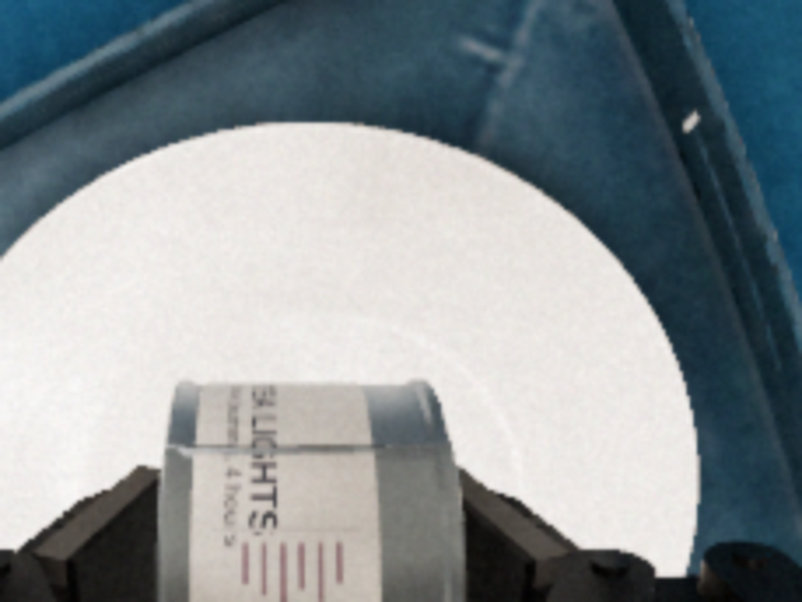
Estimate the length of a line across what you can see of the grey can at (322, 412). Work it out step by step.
Actual size ~ 3.7 cm
Endpoints: (168, 412), (444, 412)
Apparent size = 444 - 168 = 276 px
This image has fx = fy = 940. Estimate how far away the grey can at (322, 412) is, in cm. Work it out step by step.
Depth = focal length * actual size / apparent size = 940 * 3.7 / 276 = 12.6 cm
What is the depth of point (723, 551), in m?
0.108
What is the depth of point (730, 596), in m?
0.098
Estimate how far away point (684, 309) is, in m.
0.241
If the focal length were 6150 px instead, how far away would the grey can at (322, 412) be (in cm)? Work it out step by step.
Depth = focal length * actual size / apparent size = 6150 * 3.7 / 276 = 82.4 cm
